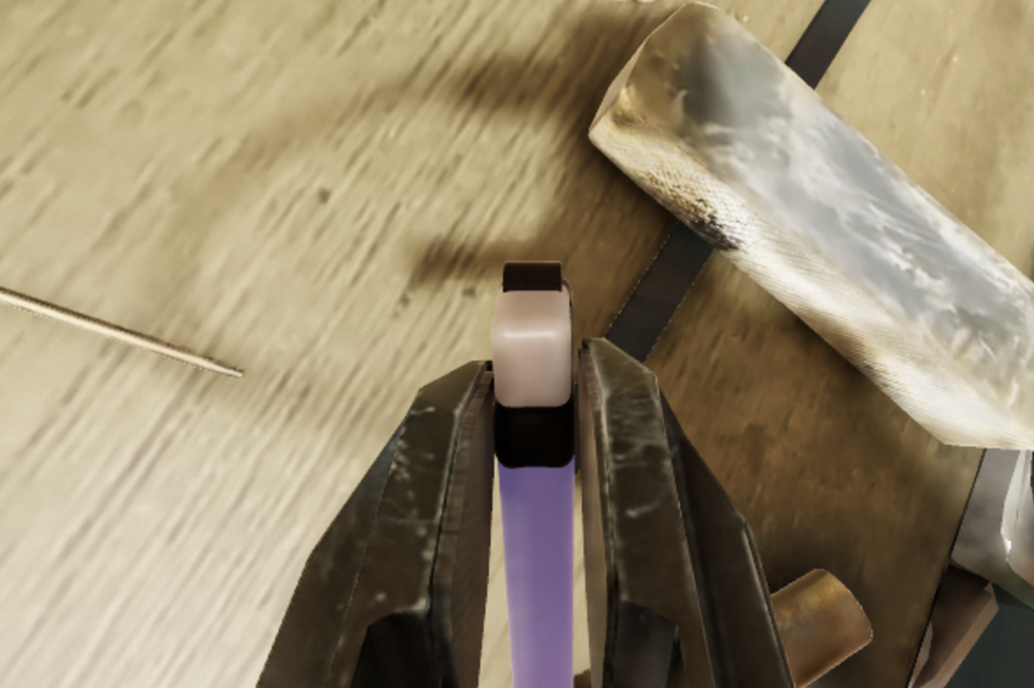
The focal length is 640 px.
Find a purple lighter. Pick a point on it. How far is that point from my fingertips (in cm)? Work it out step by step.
Where the fingertips would meet: pixel (536, 365), depth ≈ 10.3 cm
Purple lighter: pixel (542, 566), depth ≈ 9.5 cm
Forward = object depth − fingertip depth = 9.5 − 10.3 = -0.8 cm
Right of the fingertips ≈ 0.1 cm
Down from the fingertips ≈ 2.9 cm
Total distance = √(forward² + right² + down²) = √((-0.8)² + 0.1² + 2.9²) = 3.0 cm
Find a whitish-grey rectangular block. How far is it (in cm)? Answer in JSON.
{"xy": [891, 270], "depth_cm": 20.2}
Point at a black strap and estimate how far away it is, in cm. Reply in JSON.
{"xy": [843, 6], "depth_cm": 25.9}
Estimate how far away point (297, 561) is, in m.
0.178
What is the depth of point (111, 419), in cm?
17.0
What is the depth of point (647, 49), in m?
0.188
